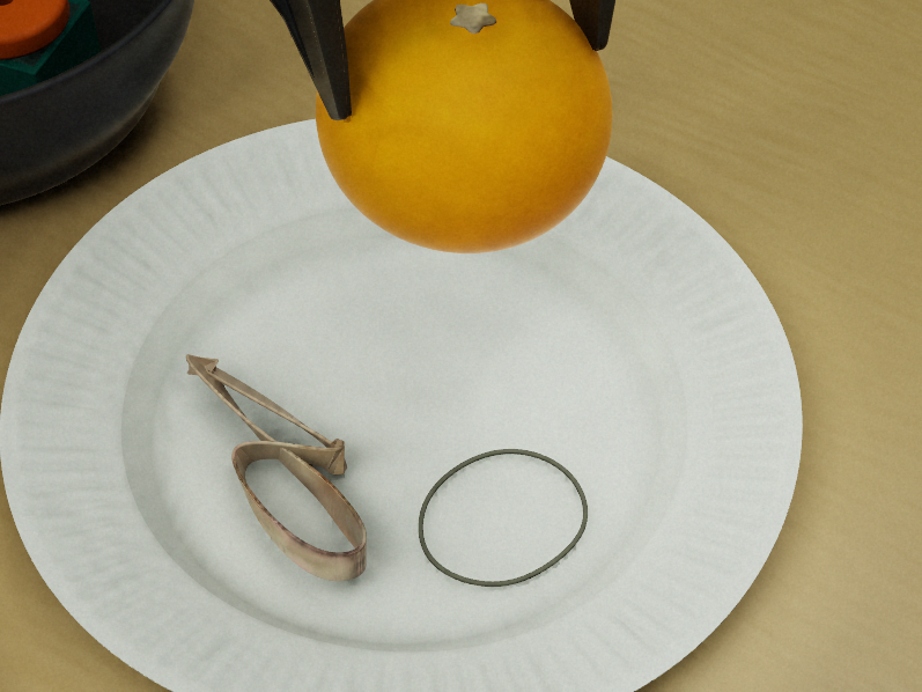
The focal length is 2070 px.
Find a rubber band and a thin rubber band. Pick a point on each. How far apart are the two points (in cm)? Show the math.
Rubber band: pixel (260, 449), depth ≈ 58.7 cm
Thin rubber band: pixel (524, 451), depth ≈ 60.0 cm
Difference in the image plane ≈ 7.5 cm
Depth difference = 60.0 - 58.7 = 1.3 cm
Total distance = √(difference in the image plane² + depth difference²) = √(7.5² + 1.3²) = 7.6 cm
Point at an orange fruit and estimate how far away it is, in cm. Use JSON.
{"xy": [454, 65], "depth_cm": 50.0}
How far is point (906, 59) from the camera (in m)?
0.719
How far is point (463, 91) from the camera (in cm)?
49.8
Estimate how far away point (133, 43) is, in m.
0.610
